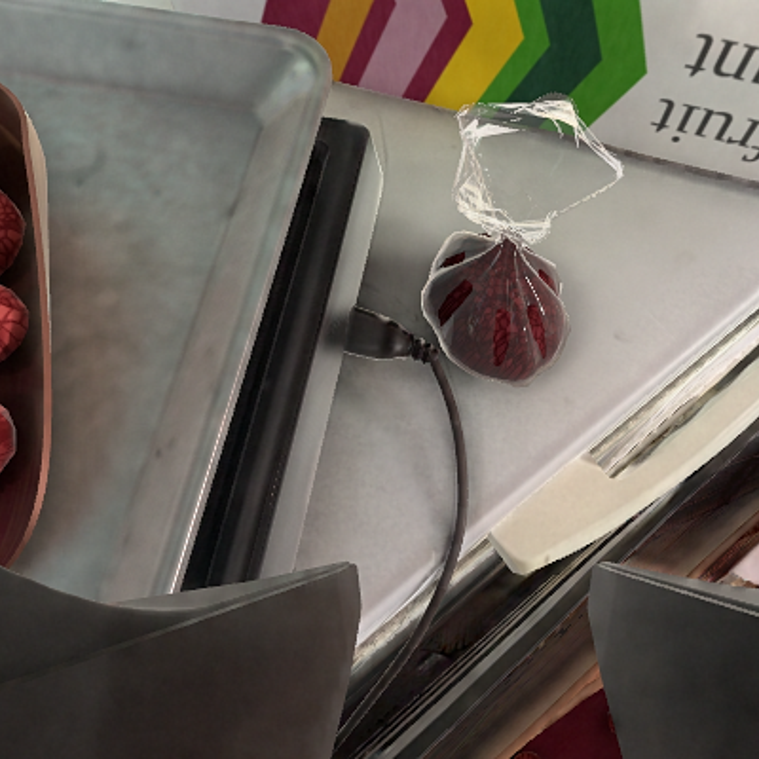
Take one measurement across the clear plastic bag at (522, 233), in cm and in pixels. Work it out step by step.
Real size ≈ 12.6 cm
Opposite edges: (494, 380), (549, 93)
Size in the image = √((549 - 494)² + (380 - 93)²) = 292 px
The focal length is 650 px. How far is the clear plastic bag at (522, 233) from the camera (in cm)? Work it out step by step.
Distance = focal length × real size / size in the image = 650 × 12.6 / 292 = 28.0 cm
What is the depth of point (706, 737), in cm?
6.5
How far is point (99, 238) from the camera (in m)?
0.210
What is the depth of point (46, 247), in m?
0.181
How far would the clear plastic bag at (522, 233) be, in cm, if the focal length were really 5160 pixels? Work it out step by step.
Distance = focal length × real size / size in the image = 5160 × 12.6 / 292 = 222.7 cm
